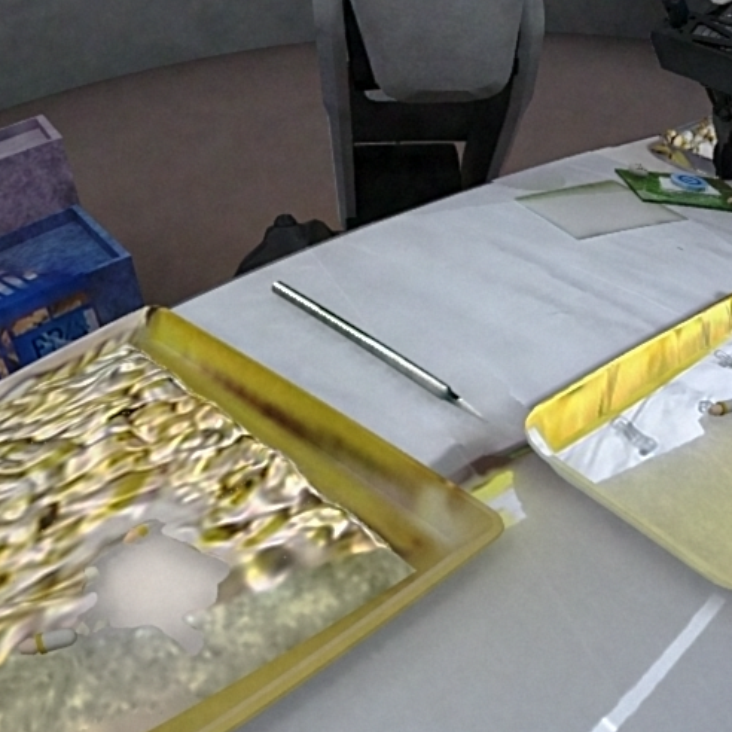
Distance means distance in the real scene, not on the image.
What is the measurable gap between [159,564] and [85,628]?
33mm

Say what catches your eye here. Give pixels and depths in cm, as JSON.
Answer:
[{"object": "yellow rimmed tray", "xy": [283, 418], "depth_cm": 24.6}]

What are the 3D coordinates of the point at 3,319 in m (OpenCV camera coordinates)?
(-0.670, -0.114, 1.116)

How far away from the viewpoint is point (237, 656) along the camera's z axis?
162 millimetres

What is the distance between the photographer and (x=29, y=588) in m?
0.177

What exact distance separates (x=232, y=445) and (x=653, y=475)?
15.2cm

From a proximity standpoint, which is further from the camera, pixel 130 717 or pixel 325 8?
pixel 325 8

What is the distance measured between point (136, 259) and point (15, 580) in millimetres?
2003

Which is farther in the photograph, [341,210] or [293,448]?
[341,210]

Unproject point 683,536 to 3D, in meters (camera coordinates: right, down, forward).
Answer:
(0.107, 0.052, 0.198)

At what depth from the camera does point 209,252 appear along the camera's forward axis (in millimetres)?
2033

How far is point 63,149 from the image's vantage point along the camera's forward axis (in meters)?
1.432

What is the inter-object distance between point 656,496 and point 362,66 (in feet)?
1.944

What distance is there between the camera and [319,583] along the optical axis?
180 millimetres

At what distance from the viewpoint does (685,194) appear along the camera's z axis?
44.5 centimetres

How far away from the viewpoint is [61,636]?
154mm

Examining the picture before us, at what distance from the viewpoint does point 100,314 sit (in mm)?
1247

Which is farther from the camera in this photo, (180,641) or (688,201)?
(688,201)
